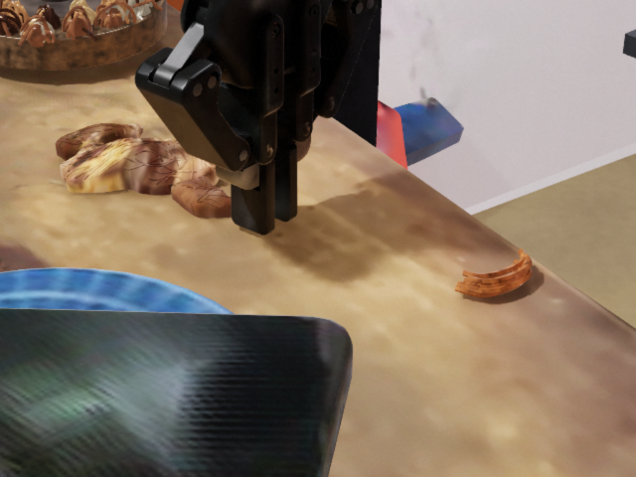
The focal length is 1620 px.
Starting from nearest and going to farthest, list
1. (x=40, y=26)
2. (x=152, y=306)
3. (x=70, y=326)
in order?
(x=70, y=326), (x=152, y=306), (x=40, y=26)

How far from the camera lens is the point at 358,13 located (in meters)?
0.707

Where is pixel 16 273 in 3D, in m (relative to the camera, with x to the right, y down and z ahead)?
(-0.090, 0.011, 0.485)

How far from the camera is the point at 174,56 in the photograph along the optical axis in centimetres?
64.3

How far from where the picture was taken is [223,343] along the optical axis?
0.429m

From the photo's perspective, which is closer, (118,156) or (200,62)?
(200,62)

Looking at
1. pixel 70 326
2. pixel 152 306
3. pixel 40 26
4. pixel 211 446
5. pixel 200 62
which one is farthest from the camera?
pixel 40 26

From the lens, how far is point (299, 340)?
0.431 m

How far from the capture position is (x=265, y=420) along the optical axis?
1.314 ft

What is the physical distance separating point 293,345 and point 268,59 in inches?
9.95

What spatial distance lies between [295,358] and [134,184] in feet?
1.118

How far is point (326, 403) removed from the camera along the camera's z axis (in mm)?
407

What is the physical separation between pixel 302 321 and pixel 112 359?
5.3cm

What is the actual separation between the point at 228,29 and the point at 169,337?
238mm

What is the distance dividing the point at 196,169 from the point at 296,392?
1.157 ft

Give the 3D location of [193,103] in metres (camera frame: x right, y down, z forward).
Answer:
(-0.049, -0.053, 0.636)

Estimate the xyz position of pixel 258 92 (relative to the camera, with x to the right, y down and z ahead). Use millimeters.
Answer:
(-24, -60, 670)

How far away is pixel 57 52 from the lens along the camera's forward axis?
84.2 centimetres

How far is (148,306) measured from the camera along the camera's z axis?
1.545ft

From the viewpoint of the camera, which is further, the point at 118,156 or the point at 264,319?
the point at 118,156

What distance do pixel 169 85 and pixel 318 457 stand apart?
278 millimetres

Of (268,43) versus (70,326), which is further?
(268,43)

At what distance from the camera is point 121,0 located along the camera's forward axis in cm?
86.4
